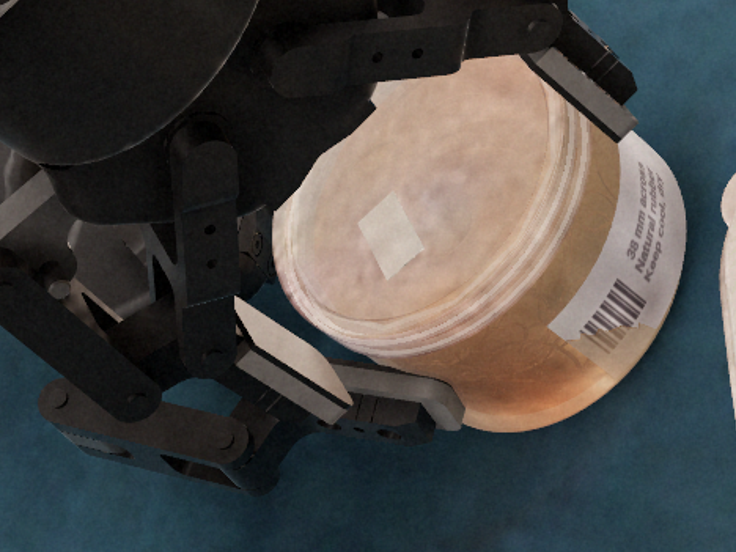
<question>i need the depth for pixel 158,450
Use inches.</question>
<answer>23.8 inches</answer>
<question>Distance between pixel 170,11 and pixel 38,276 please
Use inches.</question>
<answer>3.3 inches</answer>
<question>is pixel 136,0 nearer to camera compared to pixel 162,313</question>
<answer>yes</answer>
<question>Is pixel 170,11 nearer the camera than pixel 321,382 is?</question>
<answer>yes</answer>
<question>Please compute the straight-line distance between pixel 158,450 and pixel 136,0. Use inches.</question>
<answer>7.3 inches</answer>
